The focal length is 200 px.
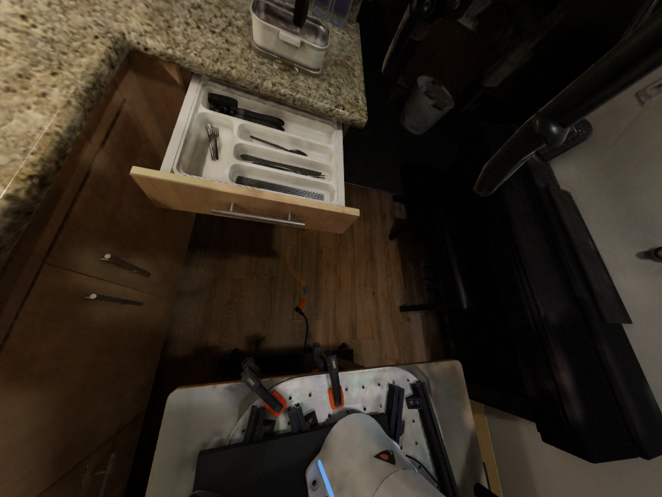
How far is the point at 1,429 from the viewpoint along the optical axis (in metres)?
0.307

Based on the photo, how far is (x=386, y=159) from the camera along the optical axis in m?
1.875

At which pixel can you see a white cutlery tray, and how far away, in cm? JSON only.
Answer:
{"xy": [229, 162], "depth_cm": 47.9}

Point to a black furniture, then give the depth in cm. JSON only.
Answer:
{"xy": [461, 256], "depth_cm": 106.4}

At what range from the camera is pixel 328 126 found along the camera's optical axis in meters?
0.640

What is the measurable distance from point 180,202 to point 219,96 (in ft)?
0.986

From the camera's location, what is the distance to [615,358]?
0.716 metres

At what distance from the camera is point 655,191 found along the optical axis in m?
0.788

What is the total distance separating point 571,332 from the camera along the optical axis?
735 millimetres

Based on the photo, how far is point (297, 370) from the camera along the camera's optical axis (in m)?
0.986

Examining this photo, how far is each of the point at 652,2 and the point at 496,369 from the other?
60.89 inches

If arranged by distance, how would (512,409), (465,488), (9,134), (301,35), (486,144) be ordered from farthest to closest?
(486,144)
(512,409)
(301,35)
(465,488)
(9,134)

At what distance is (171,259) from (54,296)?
1.610 ft

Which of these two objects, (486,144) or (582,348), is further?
(486,144)

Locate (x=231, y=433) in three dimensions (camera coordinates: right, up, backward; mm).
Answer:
(-174, -322, -350)

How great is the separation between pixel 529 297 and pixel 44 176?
1.319 m

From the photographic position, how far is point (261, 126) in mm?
544

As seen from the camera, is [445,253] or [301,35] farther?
[445,253]

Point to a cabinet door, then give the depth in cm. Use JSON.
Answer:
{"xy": [99, 383], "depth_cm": 50.5}

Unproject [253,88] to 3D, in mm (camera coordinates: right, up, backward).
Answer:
(-196, 400, -508)
